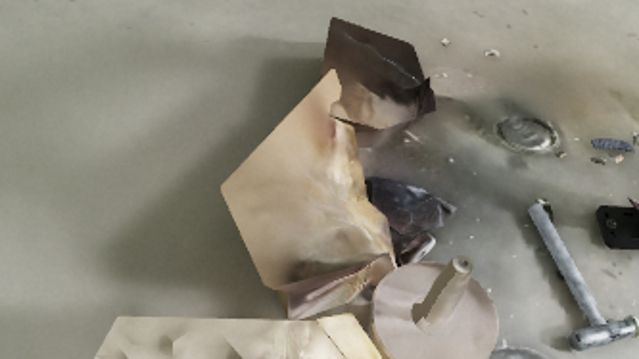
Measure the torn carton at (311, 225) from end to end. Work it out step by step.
Physical size: about 23.0 cm
Opposite edges: (277, 126), (339, 305)
Apparent size = sqrt((339 - 277)^2 + (305 - 126)^2) = 189 px
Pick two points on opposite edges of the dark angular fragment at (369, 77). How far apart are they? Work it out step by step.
Physical size: about 21.0 cm
Opposite edges: (340, 19), (398, 134)
Apparent size = sqrt((398 - 340)^2 + (134 - 19)^2) = 129 px
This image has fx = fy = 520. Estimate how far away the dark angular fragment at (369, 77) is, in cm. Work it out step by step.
Distance = focal length * physical size / apparent size = 520 * 21.0 / 129 = 84.7 cm
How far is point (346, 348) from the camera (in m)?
0.450
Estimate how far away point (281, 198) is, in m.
0.580
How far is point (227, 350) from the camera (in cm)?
45.1
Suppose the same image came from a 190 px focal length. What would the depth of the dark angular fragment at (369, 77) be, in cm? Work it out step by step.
Distance = focal length * physical size / apparent size = 190 * 21.0 / 129 = 30.9 cm
